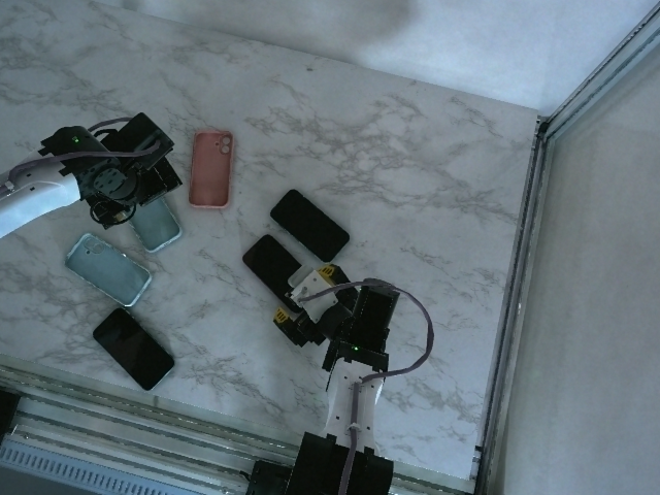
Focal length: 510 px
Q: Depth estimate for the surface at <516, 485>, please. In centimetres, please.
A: about 83.5 cm
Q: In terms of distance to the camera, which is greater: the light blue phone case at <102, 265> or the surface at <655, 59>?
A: the light blue phone case at <102, 265>
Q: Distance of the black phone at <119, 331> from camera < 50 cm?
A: no
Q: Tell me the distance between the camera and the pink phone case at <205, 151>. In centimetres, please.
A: about 97.7 cm
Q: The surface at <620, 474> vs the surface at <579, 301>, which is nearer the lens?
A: the surface at <620, 474>
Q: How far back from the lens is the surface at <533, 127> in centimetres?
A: about 100.2 cm
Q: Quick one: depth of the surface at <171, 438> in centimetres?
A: about 87.3 cm
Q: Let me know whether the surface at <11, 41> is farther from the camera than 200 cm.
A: no
